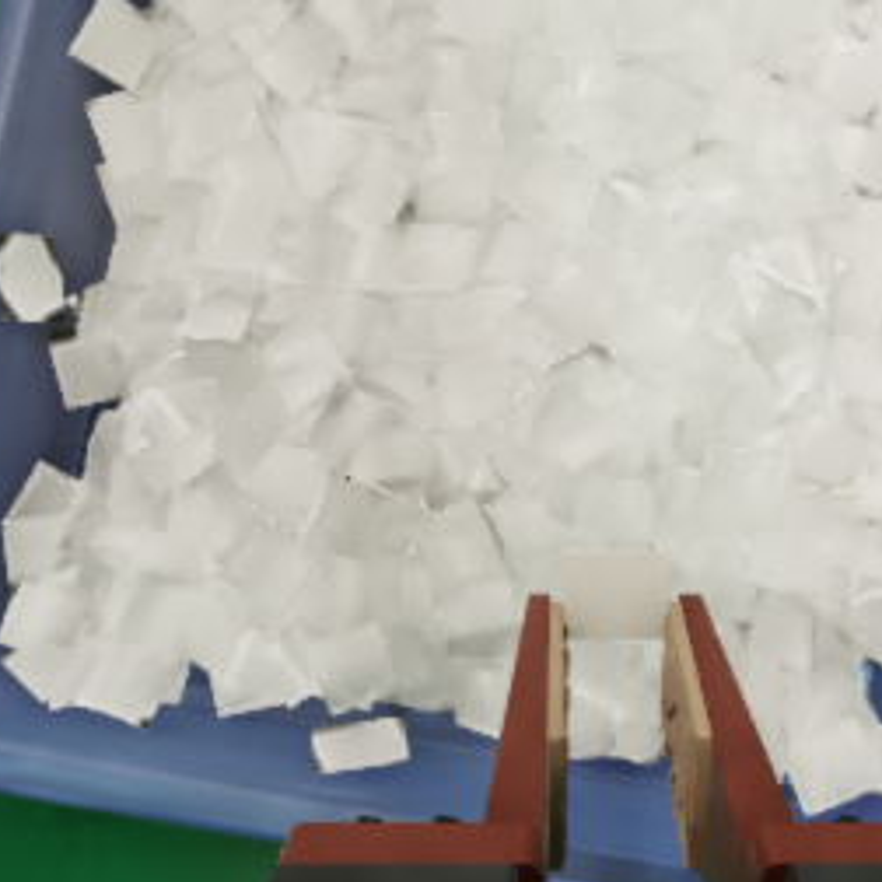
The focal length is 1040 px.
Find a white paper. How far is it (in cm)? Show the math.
Location: (596, 589)
Edges: (564, 595), (668, 595)
Apparent span = 668 − 564 = 104 px
Real span ≈ 1.7 cm
Distance from the camera = focal length × real span ÷ apparent span = 1040 × 1.7 ÷ 104 = 17.0 cm
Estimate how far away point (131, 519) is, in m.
0.24
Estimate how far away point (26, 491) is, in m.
0.24
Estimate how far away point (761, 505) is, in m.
0.24
